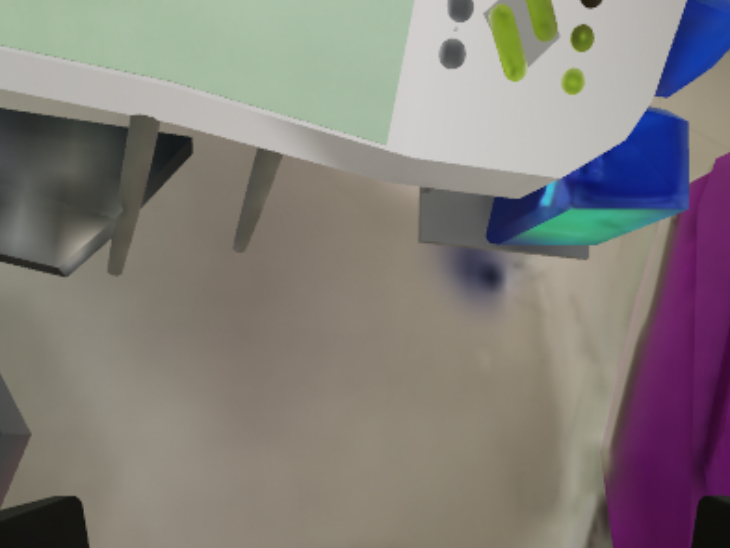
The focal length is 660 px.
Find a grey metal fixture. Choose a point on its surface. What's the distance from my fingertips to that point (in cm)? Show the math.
Where the fingertips would meet: pixel (390, 545), depth ≈ 7.7 cm
Grey metal fixture: pixel (62, 164), depth ≈ 31.4 cm
Ahead = object depth - fingertip depth = 31.4 - 7.7 = 23.7 cm
Right of the fingertips ≈ -15.9 cm
Down from the fingertips ≈ -10.7 cm
Straight-line distance = √(ahead² + right² + down²) = √(23.7² + (-15.9)² + (-10.7)²) = 30.5 cm
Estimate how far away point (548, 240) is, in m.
0.511
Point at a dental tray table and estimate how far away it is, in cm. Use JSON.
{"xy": [548, 97], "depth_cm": 30.3}
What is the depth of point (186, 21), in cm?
25.4
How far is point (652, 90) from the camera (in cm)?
31.5
